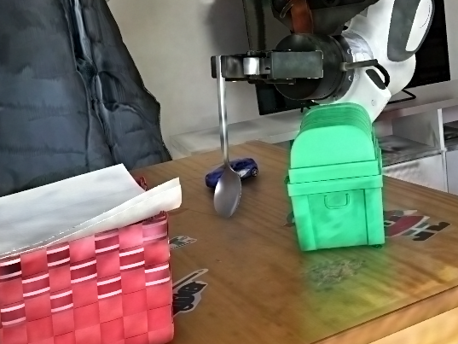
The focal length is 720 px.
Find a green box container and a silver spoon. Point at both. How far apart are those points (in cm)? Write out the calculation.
Green box container: at (320, 172), depth ≈ 57.9 cm
Silver spoon: at (223, 201), depth ≈ 73.4 cm
Gap in the image plane ≈ 9.8 cm
Depth gap = 73.4 − 57.9 = 15.5 cm
Straight-line distance = √(gap in the image plane² + depth gap²) = √(9.8² + 15.5²) = 18.3 cm
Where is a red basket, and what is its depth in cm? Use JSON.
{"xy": [130, 272], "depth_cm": 45.0}
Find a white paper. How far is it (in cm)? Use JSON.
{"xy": [61, 202], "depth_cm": 51.9}
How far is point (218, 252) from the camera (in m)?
0.632
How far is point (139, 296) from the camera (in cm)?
45.7
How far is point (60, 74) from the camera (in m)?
1.200
